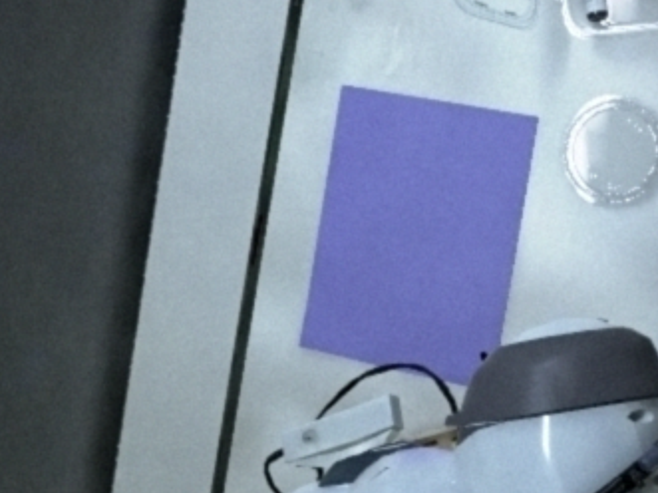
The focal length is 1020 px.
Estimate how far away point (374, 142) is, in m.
1.247
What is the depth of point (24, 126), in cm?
115.8
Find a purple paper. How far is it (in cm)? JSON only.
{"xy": [380, 245], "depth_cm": 124.9}
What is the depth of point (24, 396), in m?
1.246
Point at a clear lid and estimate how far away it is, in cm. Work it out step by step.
Pixel: (603, 156)
Edges: (574, 190), (653, 111)
Size in the image = √((653 - 574)² + (190 - 111)²) = 112 px
Real size ≈ 12.3 cm
Depth = focal length · real size / size in the image = 1020 · 12.3 / 112 = 112.0 cm
